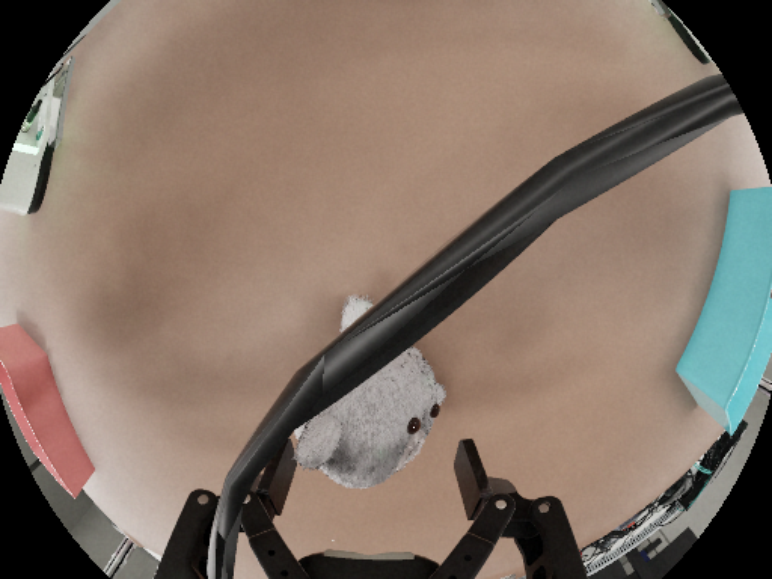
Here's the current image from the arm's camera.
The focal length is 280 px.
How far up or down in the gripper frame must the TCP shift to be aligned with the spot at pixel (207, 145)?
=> up by 17.7 centimetres
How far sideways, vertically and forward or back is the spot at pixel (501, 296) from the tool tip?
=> right by 8.8 centimetres, up by 6.3 centimetres, forward by 6.2 centimetres
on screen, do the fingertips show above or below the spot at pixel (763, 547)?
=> above
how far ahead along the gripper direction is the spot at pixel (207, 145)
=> 6.2 centimetres
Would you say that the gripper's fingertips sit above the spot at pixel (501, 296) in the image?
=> no
